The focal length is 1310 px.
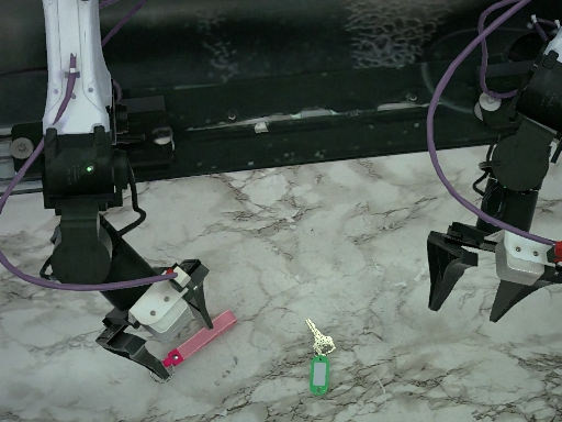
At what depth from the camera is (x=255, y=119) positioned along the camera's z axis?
5.618 feet

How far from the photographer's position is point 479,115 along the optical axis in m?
1.736

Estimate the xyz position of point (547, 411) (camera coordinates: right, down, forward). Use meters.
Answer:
(0.325, 0.244, 1.594)

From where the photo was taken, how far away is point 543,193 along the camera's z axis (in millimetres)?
1703

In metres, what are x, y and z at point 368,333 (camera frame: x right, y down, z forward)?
(0.108, 0.151, 1.616)

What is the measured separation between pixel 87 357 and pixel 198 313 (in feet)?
0.732

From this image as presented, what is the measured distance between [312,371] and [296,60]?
0.428 m

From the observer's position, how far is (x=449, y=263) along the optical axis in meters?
1.376

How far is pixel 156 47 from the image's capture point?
1742mm

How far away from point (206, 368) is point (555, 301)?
17.63 inches

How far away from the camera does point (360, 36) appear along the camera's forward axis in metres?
1.770

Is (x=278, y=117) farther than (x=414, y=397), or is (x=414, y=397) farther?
(x=278, y=117)

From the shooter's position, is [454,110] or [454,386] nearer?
[454,386]

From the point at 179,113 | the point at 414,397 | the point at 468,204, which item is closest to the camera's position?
the point at 468,204

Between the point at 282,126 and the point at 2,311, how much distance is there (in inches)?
16.90

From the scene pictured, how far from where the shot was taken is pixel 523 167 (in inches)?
51.28

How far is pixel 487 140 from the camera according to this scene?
1.725 metres
